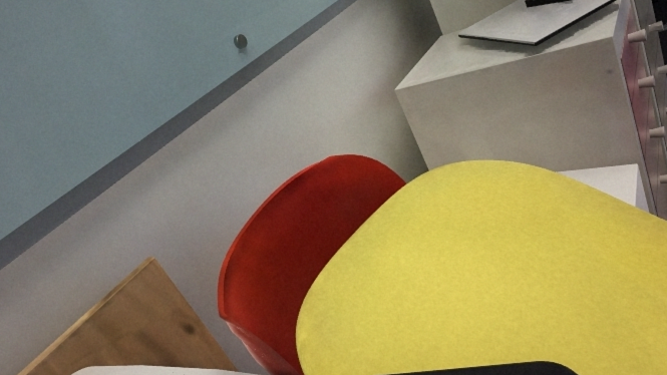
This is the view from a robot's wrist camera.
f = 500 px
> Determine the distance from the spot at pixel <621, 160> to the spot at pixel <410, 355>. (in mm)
944 mm
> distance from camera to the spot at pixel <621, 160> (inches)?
36.8 in
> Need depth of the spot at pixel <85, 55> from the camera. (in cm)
64.5 cm
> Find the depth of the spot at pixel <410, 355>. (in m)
0.149 m
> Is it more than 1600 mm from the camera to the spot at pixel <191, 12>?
No
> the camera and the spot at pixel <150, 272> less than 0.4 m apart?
No
